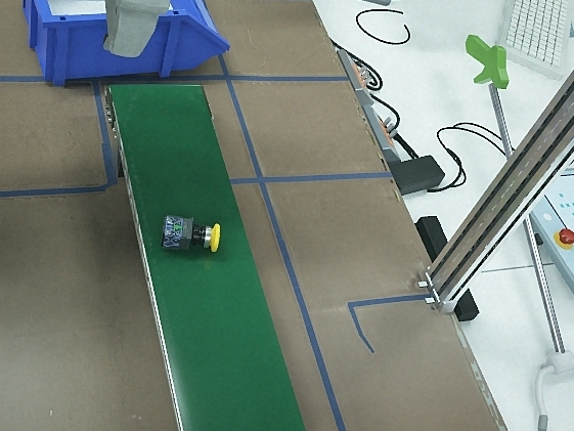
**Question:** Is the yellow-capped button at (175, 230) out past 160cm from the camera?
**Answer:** no

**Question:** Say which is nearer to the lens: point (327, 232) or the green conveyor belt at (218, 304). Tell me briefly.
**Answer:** The green conveyor belt at (218, 304).

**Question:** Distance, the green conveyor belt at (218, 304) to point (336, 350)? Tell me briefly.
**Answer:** Straight line: 20.1cm.

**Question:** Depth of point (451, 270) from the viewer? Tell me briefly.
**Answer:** Approximately 120.9cm.

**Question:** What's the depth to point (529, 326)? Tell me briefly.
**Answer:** Close to 138.8cm.

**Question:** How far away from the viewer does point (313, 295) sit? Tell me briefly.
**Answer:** I'd say 120.9cm.

